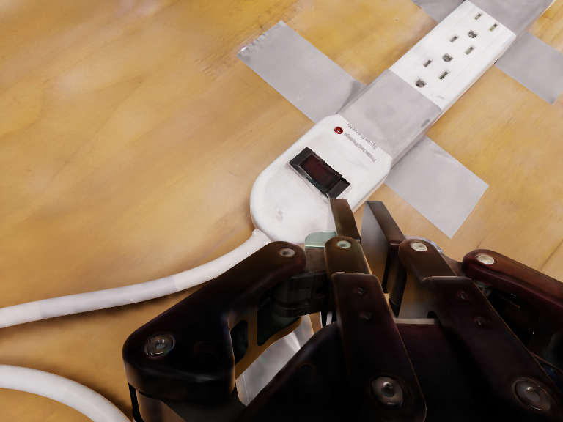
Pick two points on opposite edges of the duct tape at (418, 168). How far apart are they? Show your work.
Actual size ~ 18.7 cm
Edges: (273, 26), (477, 201)
Size in pixels = sqrt((477 - 273)**2 + (201 - 26)**2) = 269 px
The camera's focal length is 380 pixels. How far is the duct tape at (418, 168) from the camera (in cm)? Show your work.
Depth = focal length * actual size / size in pixels = 380 * 18.7 / 269 = 26.4 cm
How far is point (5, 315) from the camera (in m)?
0.174
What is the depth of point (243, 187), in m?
0.231
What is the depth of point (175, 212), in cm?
22.4
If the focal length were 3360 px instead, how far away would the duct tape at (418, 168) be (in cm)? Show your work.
Depth = focal length * actual size / size in pixels = 3360 * 18.7 / 269 = 233.6 cm
